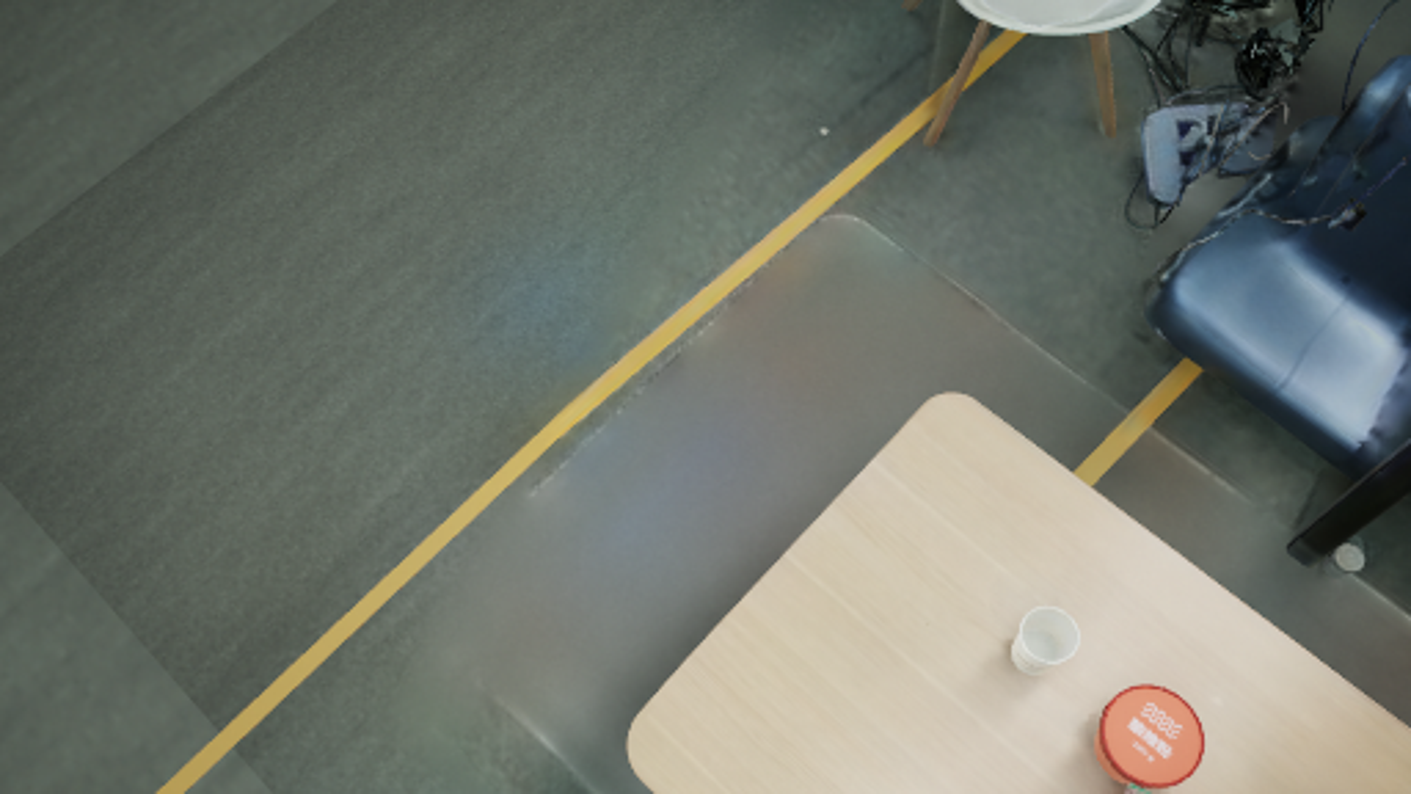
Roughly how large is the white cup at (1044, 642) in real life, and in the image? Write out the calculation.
Real span ≈ 7.6 cm
Endpoints: (1022, 620), (1063, 661)
Span in the image = √((1063 - 1022)² + (661 - 620)²) = 58 px
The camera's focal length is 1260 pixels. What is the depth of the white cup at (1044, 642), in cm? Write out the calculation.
Depth = focal length · real span / span in the image = 1260 · 7.6 / 58 = 165.1 cm
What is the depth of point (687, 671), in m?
1.63
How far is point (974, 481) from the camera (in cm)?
172.9
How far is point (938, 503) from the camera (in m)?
1.72
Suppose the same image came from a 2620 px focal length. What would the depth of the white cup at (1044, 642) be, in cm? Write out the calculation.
Depth = focal length · real span / span in the image = 2620 · 7.6 / 58 = 343.3 cm
